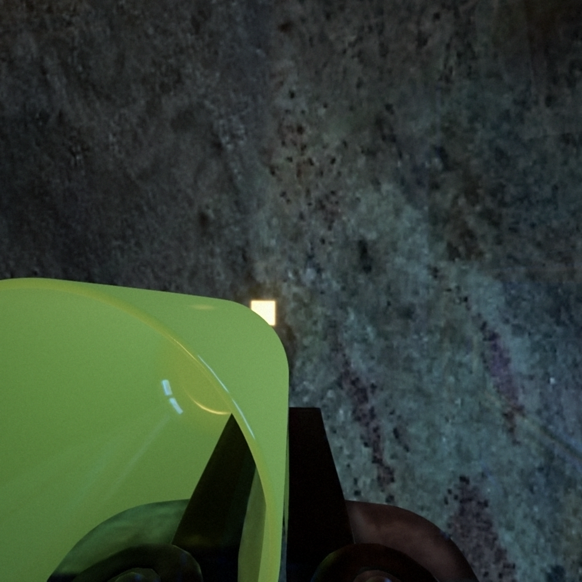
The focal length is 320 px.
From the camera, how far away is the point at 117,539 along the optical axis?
1.42 inches

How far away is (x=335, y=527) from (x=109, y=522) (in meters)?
0.027

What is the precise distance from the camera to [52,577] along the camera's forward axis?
0.103ft

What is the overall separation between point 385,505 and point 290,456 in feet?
0.047

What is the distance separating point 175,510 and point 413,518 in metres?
0.030

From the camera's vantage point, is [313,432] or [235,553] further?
[313,432]

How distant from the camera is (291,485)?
4.2 centimetres

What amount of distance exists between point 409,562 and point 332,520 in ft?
0.034

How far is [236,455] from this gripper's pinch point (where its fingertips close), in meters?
0.022

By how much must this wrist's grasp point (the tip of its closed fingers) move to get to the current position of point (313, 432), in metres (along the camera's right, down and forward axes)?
(0.007, -0.010, -0.013)

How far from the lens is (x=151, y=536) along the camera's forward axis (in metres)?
0.036

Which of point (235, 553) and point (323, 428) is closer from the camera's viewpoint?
point (235, 553)

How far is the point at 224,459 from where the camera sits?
0.157 feet

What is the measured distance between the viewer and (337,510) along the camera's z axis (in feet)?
0.122

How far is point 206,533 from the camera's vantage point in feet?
0.111

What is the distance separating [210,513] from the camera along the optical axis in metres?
0.037

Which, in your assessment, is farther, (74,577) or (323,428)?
(323,428)

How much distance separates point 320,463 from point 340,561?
0.064 feet

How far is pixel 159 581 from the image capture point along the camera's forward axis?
0.026 metres

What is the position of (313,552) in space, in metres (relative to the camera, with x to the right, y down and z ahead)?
(0.002, 0.026, 0.031)

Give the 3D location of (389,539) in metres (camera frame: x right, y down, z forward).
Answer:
(0.011, 0.028, 0.036)

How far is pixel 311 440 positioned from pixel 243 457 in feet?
0.038

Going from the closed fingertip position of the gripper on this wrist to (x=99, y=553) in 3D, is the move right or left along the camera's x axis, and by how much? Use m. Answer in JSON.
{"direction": "left", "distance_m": 0.018}

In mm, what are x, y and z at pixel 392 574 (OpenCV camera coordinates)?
(8, 24, 26)
